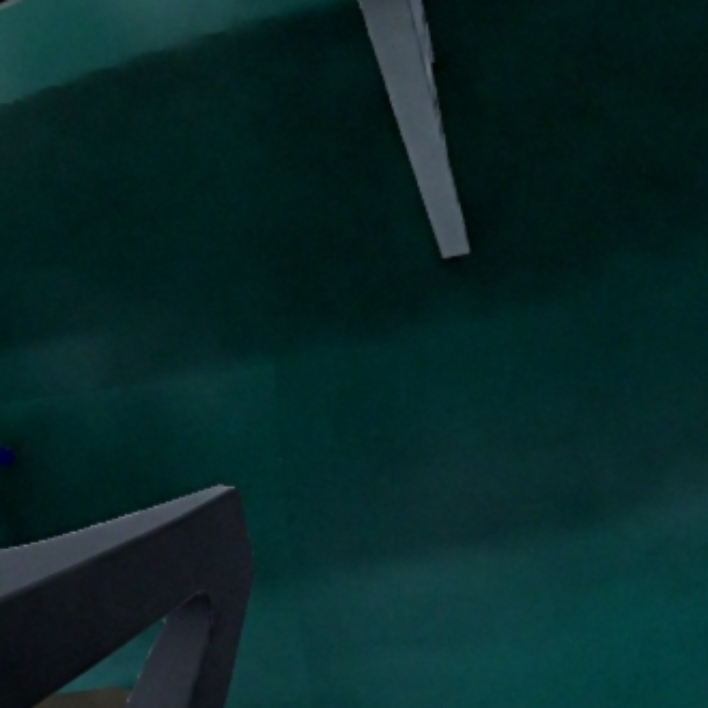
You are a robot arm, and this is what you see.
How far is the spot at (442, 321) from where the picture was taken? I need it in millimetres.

901 millimetres

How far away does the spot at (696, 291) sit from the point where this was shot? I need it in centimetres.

81.1 centimetres

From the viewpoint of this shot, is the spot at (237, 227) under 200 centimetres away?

yes

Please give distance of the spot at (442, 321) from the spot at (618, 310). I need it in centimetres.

23.9 centimetres

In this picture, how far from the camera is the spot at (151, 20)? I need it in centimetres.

131.2 centimetres

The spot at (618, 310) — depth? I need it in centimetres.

83.5 centimetres

